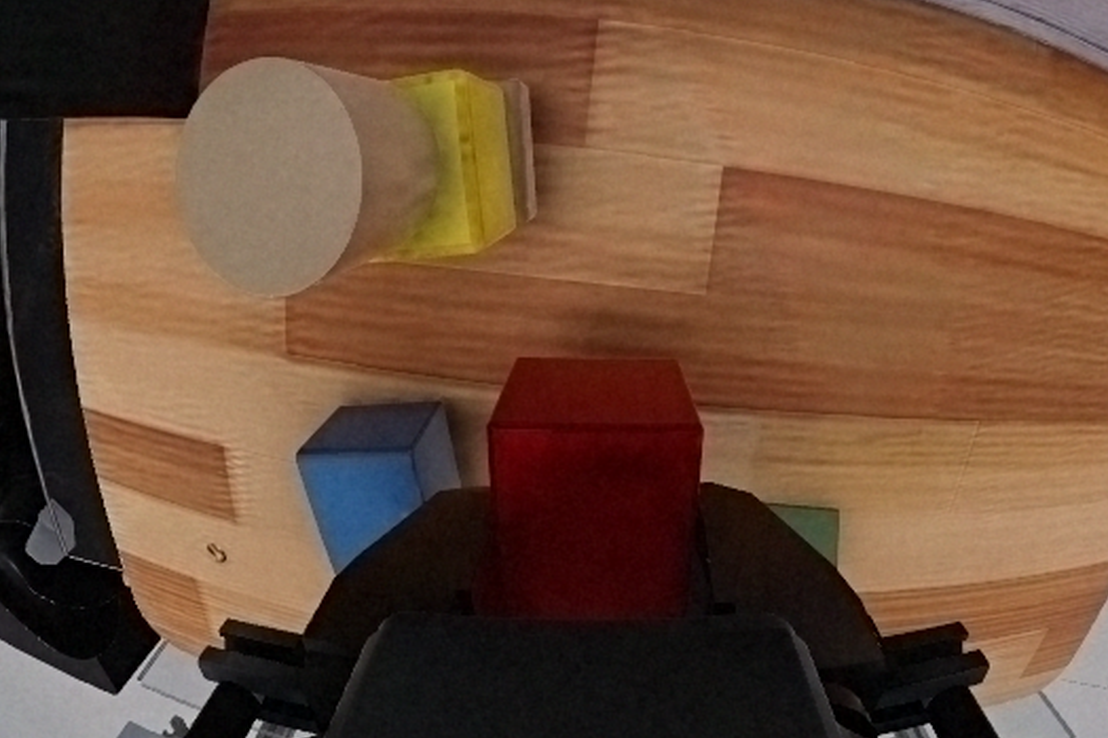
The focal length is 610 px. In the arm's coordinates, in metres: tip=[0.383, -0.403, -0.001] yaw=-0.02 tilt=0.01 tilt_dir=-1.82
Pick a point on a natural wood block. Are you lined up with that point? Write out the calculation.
Natural wood block: at (516, 94)
Where the gripper would land: (596, 420)
Offset right in the picture ≈ -0.016 m
Offset up in the picture ≈ 0.077 m
Picture right, in the arm's axes = (cos(yaw), sin(yaw)) = (cos(-0.02), sin(-0.02)) = (1.000, -0.020)
Picture up, in the arm's axes = (-sin(yaw), cos(yaw)) = (0.020, 1.000)
Move = offset right · picture right + offset up · picture up = -0.016 · (1.000, -0.020) + 0.077 · (0.020, 1.000) = (-0.014, 0.077) m
New position = tip + move = (0.383, -0.403) + (-0.014, 0.077) = (0.369, -0.326) m
Distance to move = √((-0.014)² + 0.077²) = 0.078 m
Lined up (within 0.02 m)? 0.078 ≥ 0.02, so no
